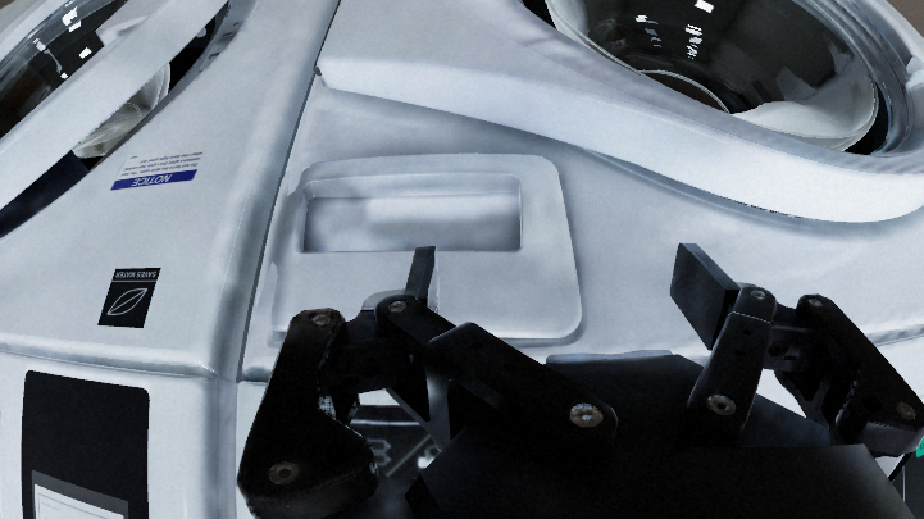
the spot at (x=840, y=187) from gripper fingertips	18 centimeters.
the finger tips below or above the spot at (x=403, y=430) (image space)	Above.
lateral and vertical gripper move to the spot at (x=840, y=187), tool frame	Right 17 centimeters and up 2 centimeters.
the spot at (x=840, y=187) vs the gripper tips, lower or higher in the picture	Higher.
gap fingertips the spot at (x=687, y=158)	10 centimeters.
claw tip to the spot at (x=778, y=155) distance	13 centimeters.
